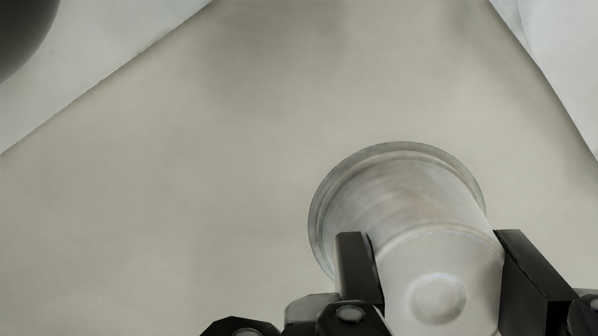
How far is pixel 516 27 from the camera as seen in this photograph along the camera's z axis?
237 millimetres

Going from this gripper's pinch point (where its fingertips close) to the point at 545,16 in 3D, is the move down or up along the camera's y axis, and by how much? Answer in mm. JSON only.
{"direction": "up", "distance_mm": 75}

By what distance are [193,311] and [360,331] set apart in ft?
0.551

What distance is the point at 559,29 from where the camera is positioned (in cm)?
22.7

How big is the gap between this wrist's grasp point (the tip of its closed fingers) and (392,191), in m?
0.021

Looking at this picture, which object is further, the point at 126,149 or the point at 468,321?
the point at 126,149

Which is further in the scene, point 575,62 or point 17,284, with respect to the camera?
point 17,284

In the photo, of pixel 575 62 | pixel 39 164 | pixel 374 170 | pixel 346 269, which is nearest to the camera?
pixel 346 269

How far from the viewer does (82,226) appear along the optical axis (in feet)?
0.857

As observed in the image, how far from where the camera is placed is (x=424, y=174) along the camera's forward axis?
178 mm

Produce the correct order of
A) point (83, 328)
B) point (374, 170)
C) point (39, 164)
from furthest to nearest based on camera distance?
point (83, 328) > point (39, 164) > point (374, 170)

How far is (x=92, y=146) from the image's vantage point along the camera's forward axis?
0.252 meters

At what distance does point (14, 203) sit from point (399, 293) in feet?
0.544

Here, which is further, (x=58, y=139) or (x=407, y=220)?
(x=58, y=139)

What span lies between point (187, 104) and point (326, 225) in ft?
0.282

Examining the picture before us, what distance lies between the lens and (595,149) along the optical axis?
0.247 metres

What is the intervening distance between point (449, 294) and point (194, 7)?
0.130 metres

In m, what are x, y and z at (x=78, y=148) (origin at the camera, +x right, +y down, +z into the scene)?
(-0.081, -0.007, 0.252)

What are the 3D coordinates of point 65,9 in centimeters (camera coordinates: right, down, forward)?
(-7.9, -5.4, 23.2)

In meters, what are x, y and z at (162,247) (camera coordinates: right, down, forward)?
(-0.053, 0.031, 0.264)

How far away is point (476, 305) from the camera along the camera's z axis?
0.519 ft

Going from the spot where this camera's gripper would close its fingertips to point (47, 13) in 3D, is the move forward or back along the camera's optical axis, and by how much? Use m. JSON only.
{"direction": "forward", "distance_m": 0.023}

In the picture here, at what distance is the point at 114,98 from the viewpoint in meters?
0.247

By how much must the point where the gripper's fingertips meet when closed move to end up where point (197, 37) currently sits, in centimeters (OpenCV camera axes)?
(-6.7, -7.1, 7.3)

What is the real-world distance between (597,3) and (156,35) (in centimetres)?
14.8

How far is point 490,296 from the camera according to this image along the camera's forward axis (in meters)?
0.158

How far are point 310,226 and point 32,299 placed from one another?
13.5cm
